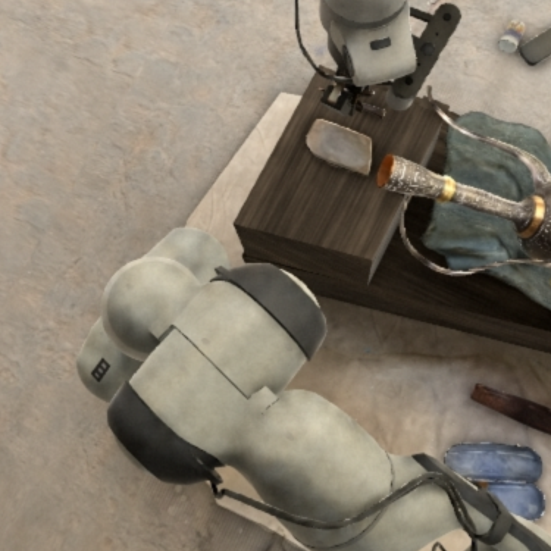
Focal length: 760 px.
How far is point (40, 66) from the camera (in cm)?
152.7
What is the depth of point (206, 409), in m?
0.628
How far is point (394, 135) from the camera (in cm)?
106.2
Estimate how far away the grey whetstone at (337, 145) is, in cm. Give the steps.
Physical size ≈ 9.6 cm
Edges: (307, 134), (371, 158)
Size in the image = √((371 − 307)² + (158 − 134)²) = 68 px
Depth = focal length × physical size ÷ size in the image = 760 × 9.6 ÷ 68 = 107.3 cm
